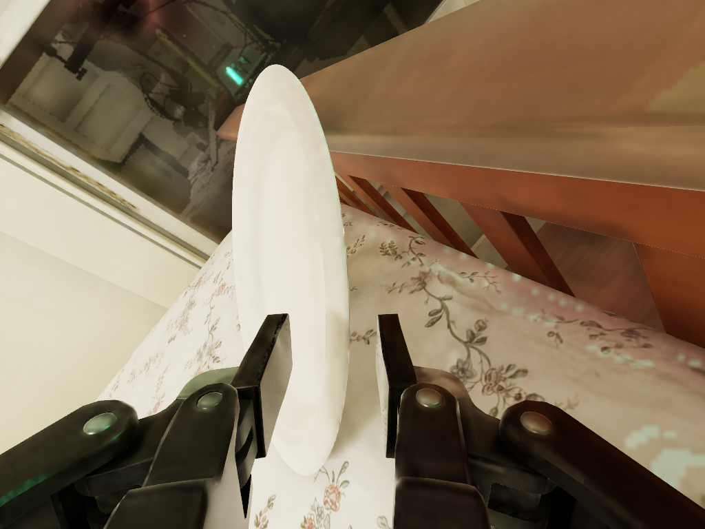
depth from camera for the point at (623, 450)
~12.8 centimeters

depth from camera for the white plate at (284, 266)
~24.8 centimeters

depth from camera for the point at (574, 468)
~5.3 centimeters

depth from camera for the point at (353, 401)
~21.2 centimeters

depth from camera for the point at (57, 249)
~62.2 centimeters

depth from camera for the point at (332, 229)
~12.8 centimeters

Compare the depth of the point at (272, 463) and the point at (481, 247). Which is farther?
the point at (481, 247)

